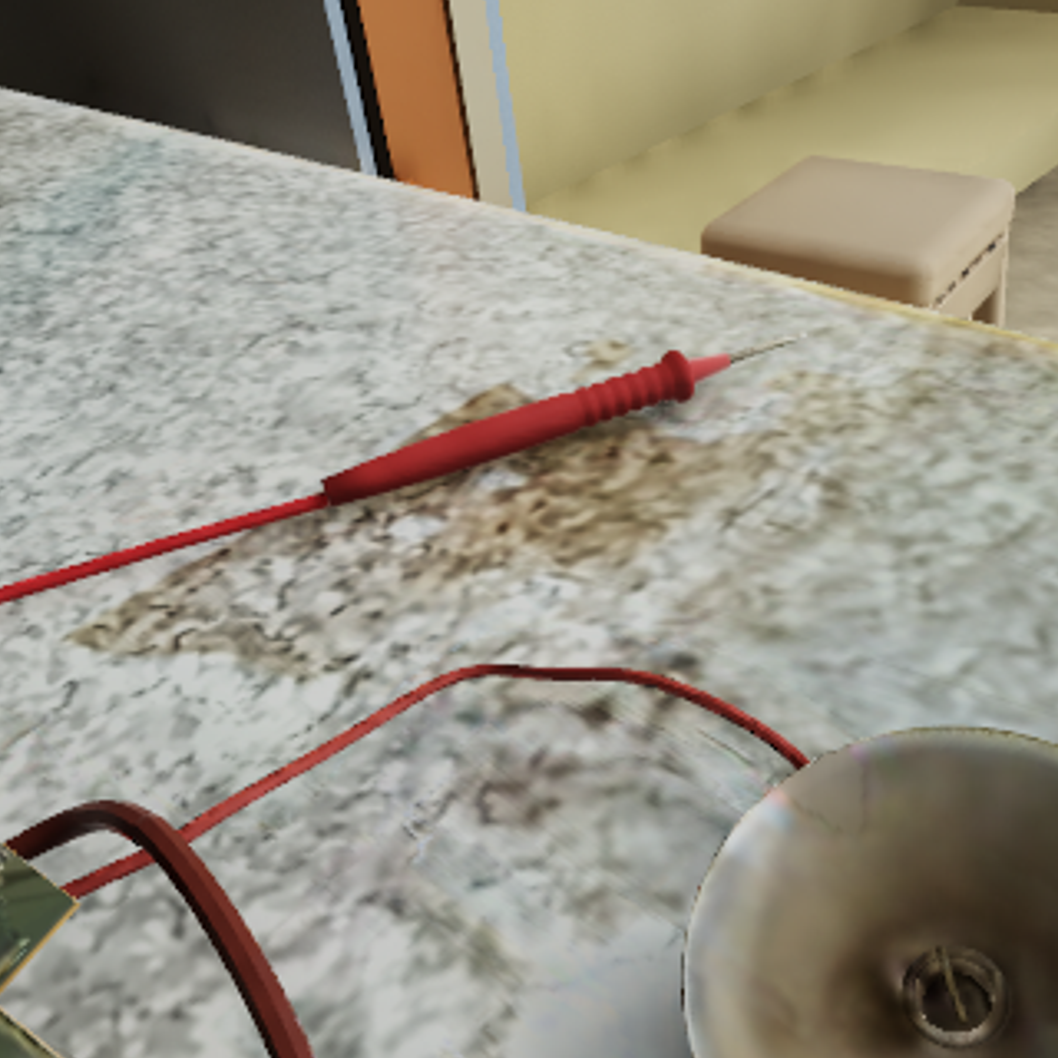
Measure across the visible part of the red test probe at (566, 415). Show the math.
Physical size ≈ 12.5 cm
Edges: (327, 501), (798, 333)
Size in the image = √((798 - 327)² + (501 - 333)²) = 500 px
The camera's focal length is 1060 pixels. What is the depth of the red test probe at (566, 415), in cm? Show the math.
Depth = focal length × physical size / size in the image = 1060 × 12.5 / 500 = 26.5 cm
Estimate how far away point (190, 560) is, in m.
0.232
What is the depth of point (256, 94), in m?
1.027
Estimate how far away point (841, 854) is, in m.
0.132
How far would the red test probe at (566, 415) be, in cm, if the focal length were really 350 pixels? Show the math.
Depth = focal length × physical size / size in the image = 350 × 12.5 / 500 = 8.8 cm
